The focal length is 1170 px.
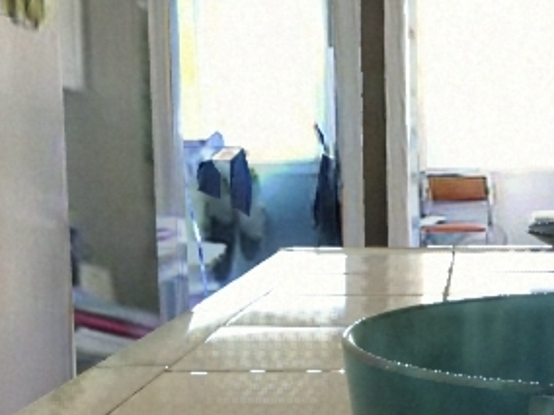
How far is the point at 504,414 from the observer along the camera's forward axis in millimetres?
161

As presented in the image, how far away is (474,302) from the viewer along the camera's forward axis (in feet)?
0.795

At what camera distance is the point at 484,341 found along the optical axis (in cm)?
24.3

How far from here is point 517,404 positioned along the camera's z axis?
0.159 m
